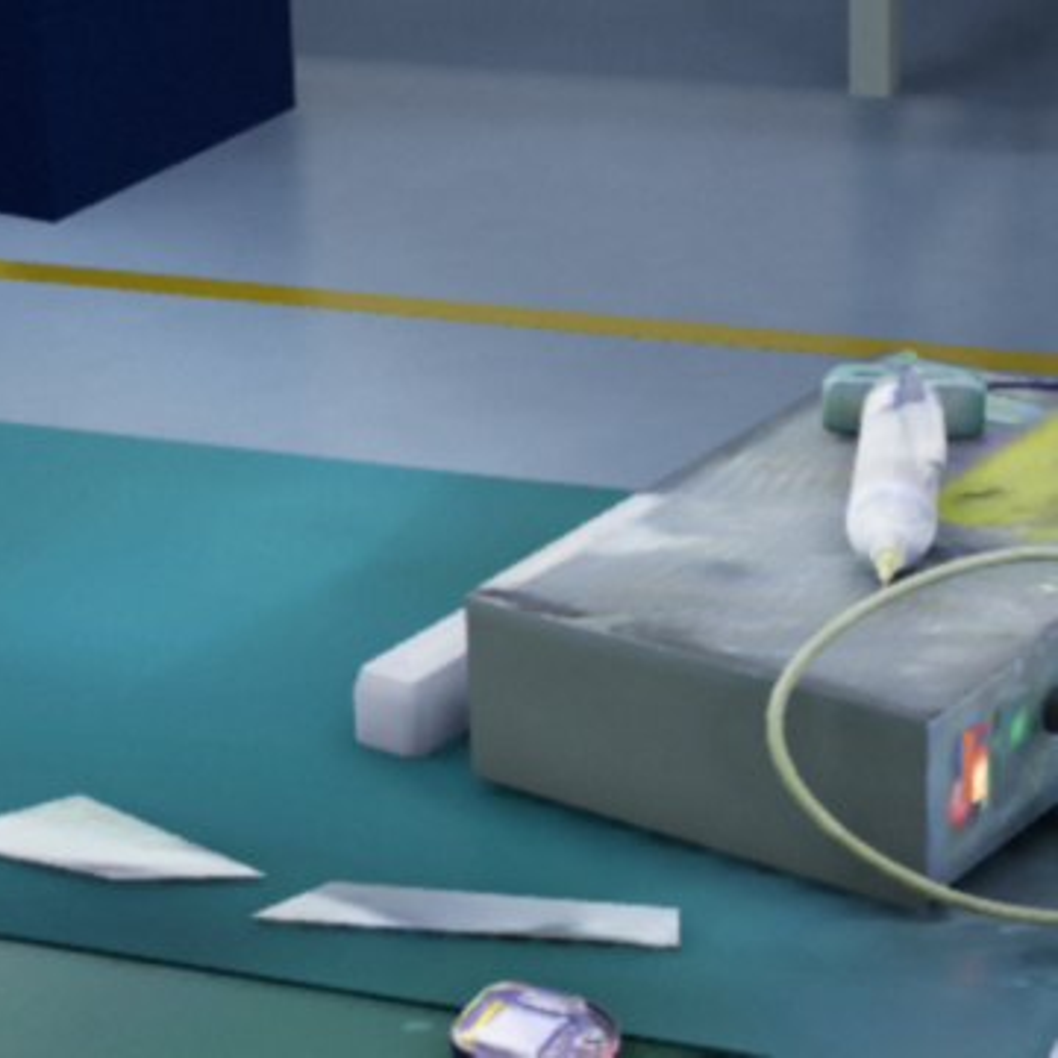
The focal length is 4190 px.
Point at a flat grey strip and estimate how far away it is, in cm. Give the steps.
Pixel: (539, 915)
Edges: (288, 900), (678, 927)
Apparent size = √((678 − 288)² + (927 − 900)²) = 391 px
Real size ≈ 10.8 cm
Distance = focal length × real size ÷ apparent size = 4190 × 10.8 ÷ 391 = 115.7 cm
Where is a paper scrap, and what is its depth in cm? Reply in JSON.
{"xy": [127, 850], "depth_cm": 119.6}
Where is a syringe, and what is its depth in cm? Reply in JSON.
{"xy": [906, 509], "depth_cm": 118.3}
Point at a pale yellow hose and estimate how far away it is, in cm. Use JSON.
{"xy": [1024, 912], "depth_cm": 110.1}
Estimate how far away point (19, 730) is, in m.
1.279
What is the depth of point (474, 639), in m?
1.205
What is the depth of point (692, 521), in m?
1.238
